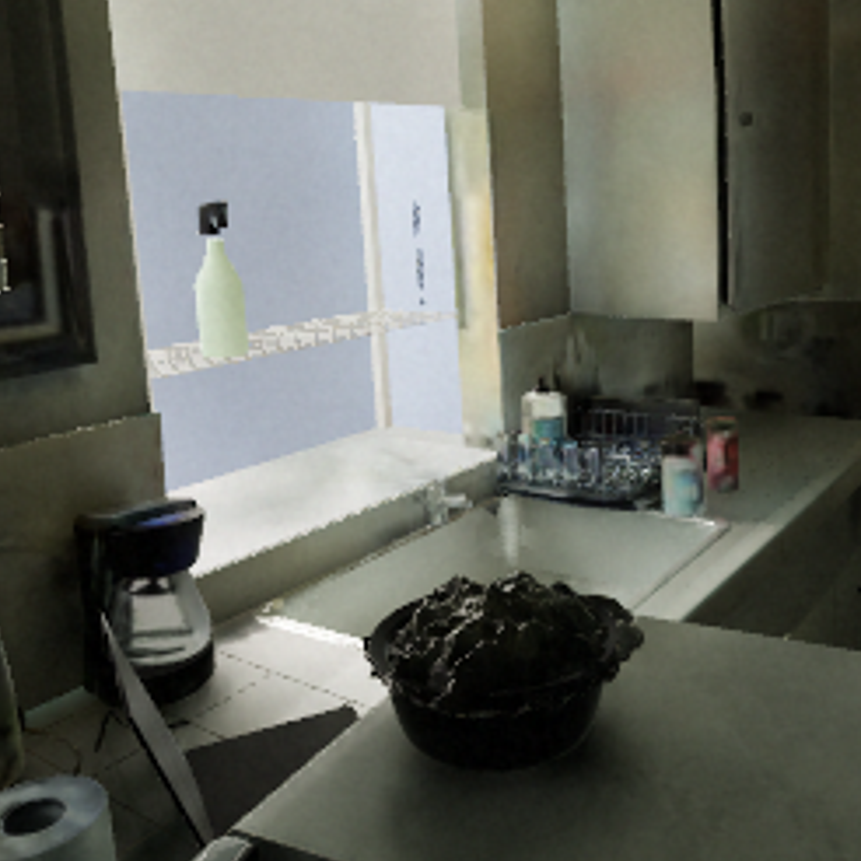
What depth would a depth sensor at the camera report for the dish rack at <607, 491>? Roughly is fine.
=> 2.0 m, roughly.
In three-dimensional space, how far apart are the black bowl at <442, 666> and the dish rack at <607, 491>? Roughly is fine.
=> Somewhere around 1.4 m.
